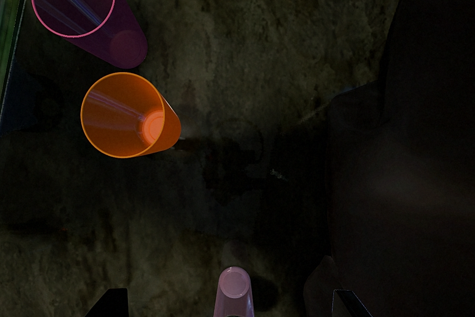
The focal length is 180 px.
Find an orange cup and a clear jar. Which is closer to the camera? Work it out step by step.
Orange cup: at (148, 121), depth ~ 24.8 cm
Clear jar: at (235, 282), depth ~ 21.5 cm
Comparison: 21.5 < 24.8
Answer: clear jar
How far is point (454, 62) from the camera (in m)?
0.178
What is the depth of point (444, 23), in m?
0.184
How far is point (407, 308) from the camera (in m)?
0.185
